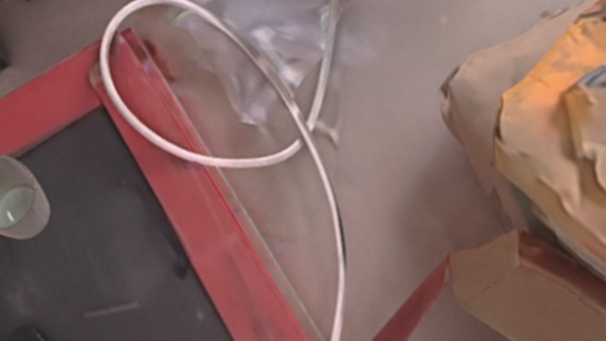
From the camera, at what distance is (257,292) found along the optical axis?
7.670 feet

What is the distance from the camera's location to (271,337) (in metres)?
2.327

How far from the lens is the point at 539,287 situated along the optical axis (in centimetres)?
221.9

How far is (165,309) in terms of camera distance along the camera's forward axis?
2.347 meters

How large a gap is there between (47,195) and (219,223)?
0.167 metres

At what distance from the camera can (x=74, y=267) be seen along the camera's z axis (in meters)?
2.366

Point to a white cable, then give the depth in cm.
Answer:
[293,108], 243.0 cm

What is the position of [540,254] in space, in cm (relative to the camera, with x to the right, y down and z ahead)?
(21.0, 7.4, 223.0)

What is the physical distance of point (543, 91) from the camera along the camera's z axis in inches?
87.20

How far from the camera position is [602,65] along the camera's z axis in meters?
2.216

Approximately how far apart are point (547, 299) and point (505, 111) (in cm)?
16.9

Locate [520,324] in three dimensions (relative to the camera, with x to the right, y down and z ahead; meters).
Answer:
(0.192, 0.136, 2.226)

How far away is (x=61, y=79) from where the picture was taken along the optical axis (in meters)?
2.403
